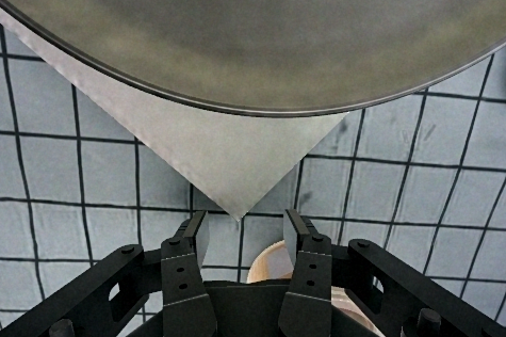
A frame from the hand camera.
What forward advance puts the fingertips level with the spot at (485, 199)?
A) 0.8 centimeters B) 1.6 centimeters C) 2.9 centimeters
Answer:
C)
By how much should the gripper move forward to bring its tips level with the spot at (247, 219)?
A) 6.0 centimeters B) 0.6 centimeters C) 2.9 centimeters D) 1.4 centimeters
Answer:
C)
If the gripper moves 6.2 centimeters in the direction it points, is it still short of the spot at (66, 249), or not?
A) Yes B) No
Answer:
B)
To get the tool pointing straight at the spot at (485, 199), which way do I go and by how much?
A) 17.9 centimeters left, then 0.6 centimeters up B) 17.9 centimeters right, then 0.6 centimeters up
Answer:
B)
